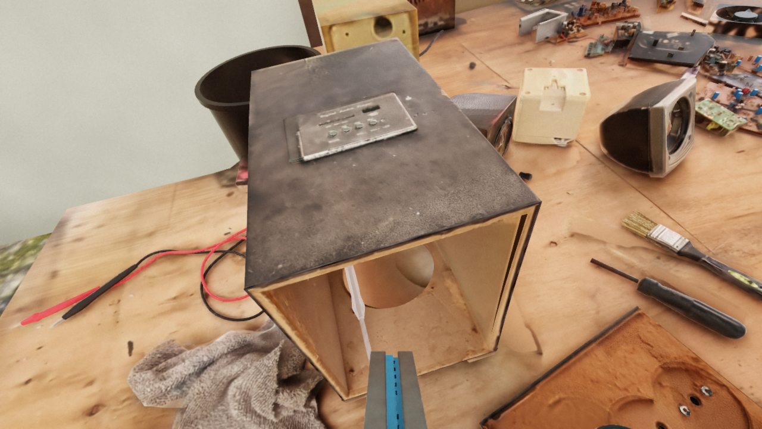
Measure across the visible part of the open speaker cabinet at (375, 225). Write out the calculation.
Physical size ≈ 33.0 cm
Edges: (250, 84), (490, 355)
Size in the image = √((490 - 250)² + (355 - 84)²) = 362 px
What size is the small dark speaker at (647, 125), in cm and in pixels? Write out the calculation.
Physical size ≈ 12.2 cm
Edges: (647, 88), (647, 173)
Size in the image = 173 - 88 = 85 px
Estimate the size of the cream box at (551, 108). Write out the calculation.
Physical size ≈ 12.4 cm
Edges: (551, 67), (551, 144)
Size in the image = 144 - 67 = 77 px
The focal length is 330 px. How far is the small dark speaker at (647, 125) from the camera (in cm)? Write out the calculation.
Distance = focal length · physical size / size in the image = 330 · 12.2 / 85 = 47.4 cm
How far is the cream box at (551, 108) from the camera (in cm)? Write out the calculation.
Distance = focal length · physical size / size in the image = 330 · 12.4 / 77 = 53.1 cm
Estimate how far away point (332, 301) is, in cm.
36.2
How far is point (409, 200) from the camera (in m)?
0.18
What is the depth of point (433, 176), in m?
0.19
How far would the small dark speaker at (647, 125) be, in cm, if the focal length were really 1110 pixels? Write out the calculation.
Distance = focal length · physical size / size in the image = 1110 · 12.2 / 85 = 159.3 cm
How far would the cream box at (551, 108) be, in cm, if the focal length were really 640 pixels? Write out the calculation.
Distance = focal length · physical size / size in the image = 640 · 12.4 / 77 = 103.1 cm
